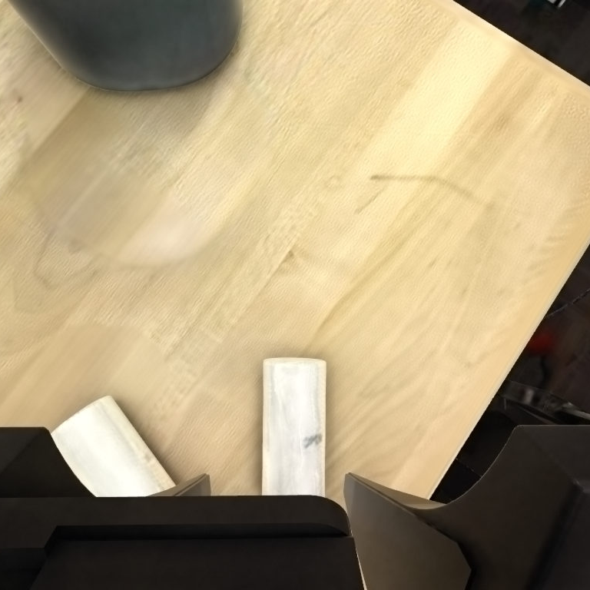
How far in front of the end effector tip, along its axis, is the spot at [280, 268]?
9.6 centimeters
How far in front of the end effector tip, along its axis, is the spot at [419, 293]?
8.7 centimeters
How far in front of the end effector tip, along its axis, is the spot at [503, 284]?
8.9 centimeters
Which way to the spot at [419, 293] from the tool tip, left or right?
right
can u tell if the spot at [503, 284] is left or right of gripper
right
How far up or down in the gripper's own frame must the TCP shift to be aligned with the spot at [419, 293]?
up by 5.2 centimeters
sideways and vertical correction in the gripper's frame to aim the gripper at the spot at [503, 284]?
right by 14.0 centimeters, then up by 5.6 centimeters
